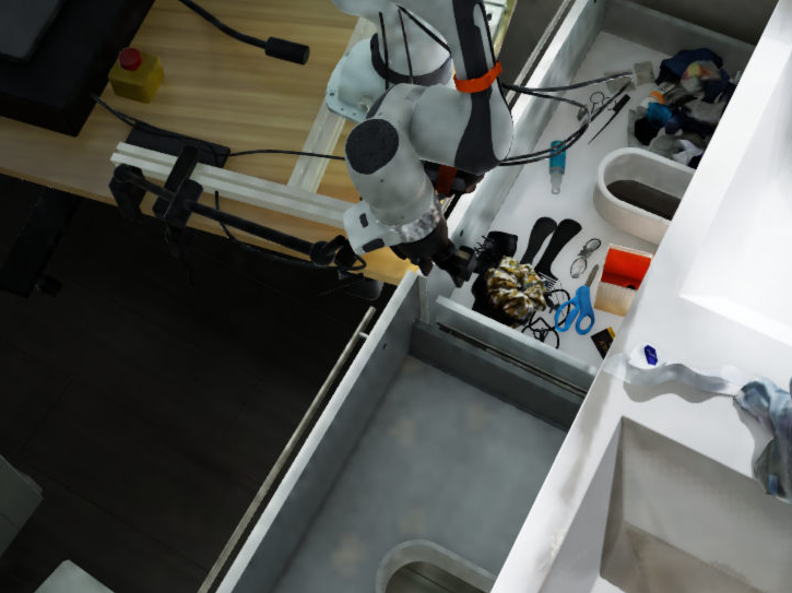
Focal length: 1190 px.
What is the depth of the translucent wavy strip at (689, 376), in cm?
152.0
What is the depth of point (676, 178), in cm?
198.8
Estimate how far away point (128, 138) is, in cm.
199.8
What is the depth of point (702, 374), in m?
1.547
